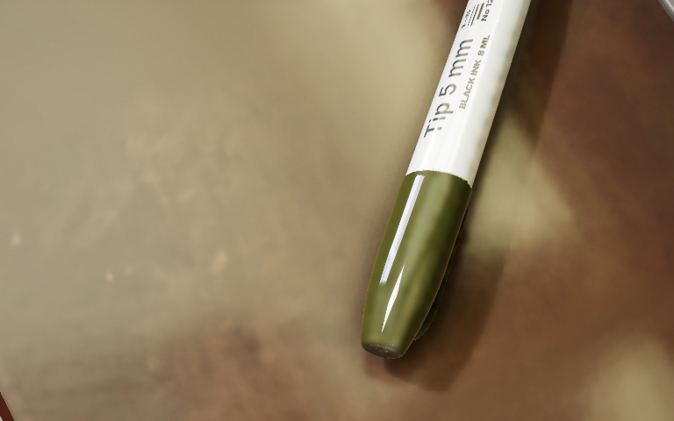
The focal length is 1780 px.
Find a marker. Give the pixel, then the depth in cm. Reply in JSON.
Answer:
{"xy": [487, 62], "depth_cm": 49.1}

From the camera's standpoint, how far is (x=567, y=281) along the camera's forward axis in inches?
19.11

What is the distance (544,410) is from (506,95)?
0.094 metres

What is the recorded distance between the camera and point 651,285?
0.484 meters

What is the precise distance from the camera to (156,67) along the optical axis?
516mm

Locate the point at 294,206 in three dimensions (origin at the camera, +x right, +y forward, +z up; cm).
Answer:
(-1.2, 49.7, 0.1)

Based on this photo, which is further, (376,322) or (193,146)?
(193,146)

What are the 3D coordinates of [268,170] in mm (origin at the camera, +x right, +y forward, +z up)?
(-19, 501, 11)

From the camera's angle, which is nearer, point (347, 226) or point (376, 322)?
point (376, 322)

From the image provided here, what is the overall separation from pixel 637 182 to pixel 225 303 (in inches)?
4.71

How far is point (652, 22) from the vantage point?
1.691 ft

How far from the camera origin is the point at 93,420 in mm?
475

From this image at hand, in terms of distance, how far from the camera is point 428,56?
0.514m

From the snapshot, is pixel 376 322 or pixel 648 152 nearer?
pixel 376 322

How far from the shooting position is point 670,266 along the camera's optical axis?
48.6 cm

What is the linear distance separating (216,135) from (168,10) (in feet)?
0.144

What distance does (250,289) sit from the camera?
0.488m

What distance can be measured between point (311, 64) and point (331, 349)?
0.285 ft
